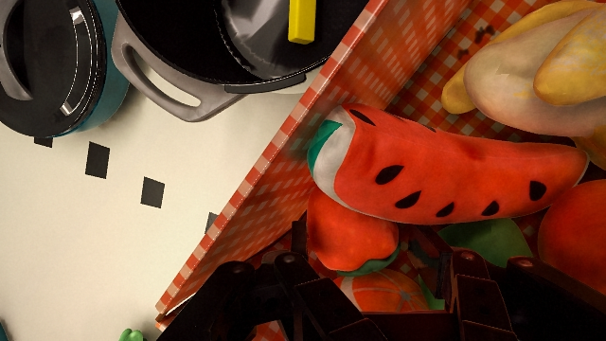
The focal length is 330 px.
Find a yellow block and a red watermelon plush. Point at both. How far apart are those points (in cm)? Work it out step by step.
Yellow block: pixel (307, 15), depth ≈ 17.3 cm
Red watermelon plush: pixel (382, 169), depth ≈ 12.0 cm
Gap in the image plane ≈ 8.6 cm
Depth gap = 17.3 - 12.0 = 5.3 cm
Straight-line distance = √(gap in the image plane² + depth gap²) = √(8.6² + 5.3²) = 10.1 cm
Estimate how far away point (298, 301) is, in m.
0.099
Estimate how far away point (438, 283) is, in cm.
13.5
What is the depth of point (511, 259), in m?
0.122
